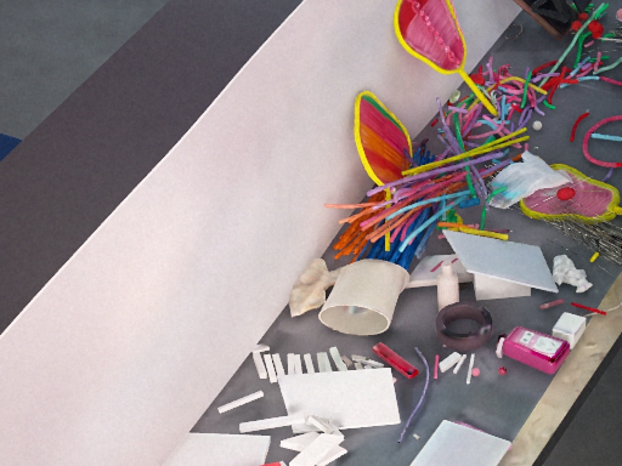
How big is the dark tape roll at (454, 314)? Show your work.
Physical span ≈ 9.4 cm
Edges: (434, 325), (492, 325)
Apparent span = 492 - 434 = 58 px
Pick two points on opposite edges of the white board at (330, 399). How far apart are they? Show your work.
Physical span ≈ 17.4 cm
Edges: (285, 404), (394, 394)
Apparent span = sqrt((394 - 285)^2 + (404 - 394)^2) = 109 px
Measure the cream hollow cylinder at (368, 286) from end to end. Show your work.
Physical span ≈ 13.7 cm
Edges: (348, 333), (380, 259)
Apparent span = sqrt((380 - 348)^2 + (333 - 259)^2) = 81 px
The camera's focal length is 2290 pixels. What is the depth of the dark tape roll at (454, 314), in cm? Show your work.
Depth = focal length * physical span / apparent span = 2290 * 9.4 / 58 = 371.1 cm
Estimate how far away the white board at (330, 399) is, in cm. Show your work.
Depth = focal length * physical span / apparent span = 2290 * 17.4 / 109 = 365.6 cm
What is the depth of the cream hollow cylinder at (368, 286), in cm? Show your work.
Depth = focal length * physical span / apparent span = 2290 * 13.7 / 81 = 387.3 cm
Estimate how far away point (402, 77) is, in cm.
410.0
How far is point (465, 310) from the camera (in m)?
3.764
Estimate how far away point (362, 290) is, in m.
3.747
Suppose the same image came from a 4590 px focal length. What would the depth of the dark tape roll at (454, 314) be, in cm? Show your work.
Depth = focal length * physical span / apparent span = 4590 * 9.4 / 58 = 743.9 cm
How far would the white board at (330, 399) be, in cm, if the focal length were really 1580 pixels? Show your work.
Depth = focal length * physical span / apparent span = 1580 * 17.4 / 109 = 252.2 cm
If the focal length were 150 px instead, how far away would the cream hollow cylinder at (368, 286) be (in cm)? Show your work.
Depth = focal length * physical span / apparent span = 150 * 13.7 / 81 = 25.4 cm
